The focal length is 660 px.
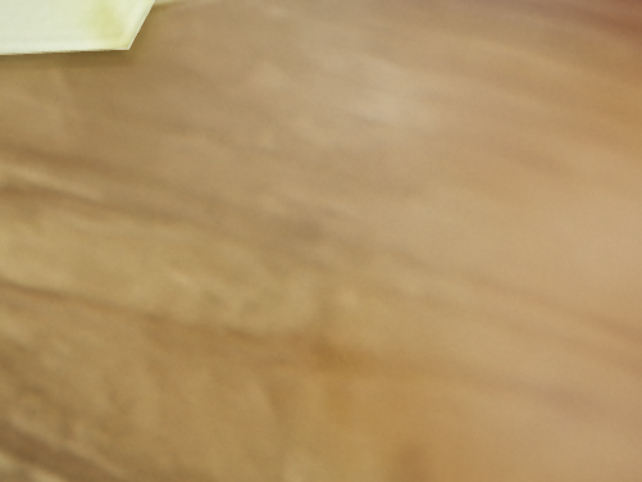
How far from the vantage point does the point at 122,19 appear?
0.474 ft

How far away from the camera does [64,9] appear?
0.144 meters

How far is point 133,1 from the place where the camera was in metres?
0.145

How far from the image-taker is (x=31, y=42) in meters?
0.143

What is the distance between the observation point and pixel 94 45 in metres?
0.144

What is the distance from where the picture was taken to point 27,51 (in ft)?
0.470

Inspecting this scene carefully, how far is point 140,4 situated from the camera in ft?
0.475

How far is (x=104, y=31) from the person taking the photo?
0.144 metres
